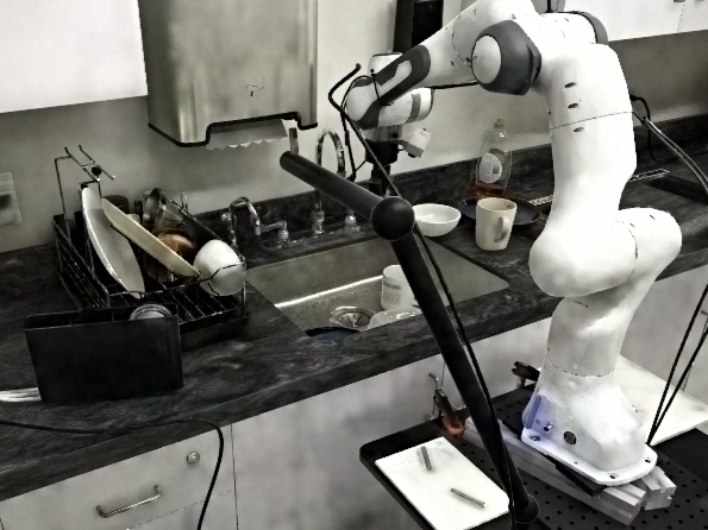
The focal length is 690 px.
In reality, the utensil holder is 6.0 inches wide.
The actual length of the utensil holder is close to 9.5 inches.
